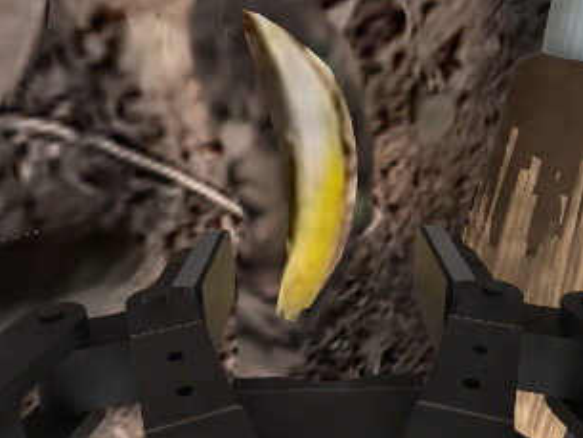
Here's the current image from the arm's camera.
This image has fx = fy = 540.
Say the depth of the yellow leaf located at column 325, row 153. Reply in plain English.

I'd say 18.8 centimetres.

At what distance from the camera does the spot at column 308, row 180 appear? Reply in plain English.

I'd say 18.8 centimetres.

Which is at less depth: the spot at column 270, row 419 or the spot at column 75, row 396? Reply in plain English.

I'd say the spot at column 270, row 419.

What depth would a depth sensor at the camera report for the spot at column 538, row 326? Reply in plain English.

Depth: 10.4 centimetres.

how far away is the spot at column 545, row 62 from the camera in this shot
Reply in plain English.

Estimated at 15.8 centimetres.

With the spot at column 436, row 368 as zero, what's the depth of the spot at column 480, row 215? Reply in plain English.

by 10.0 centimetres

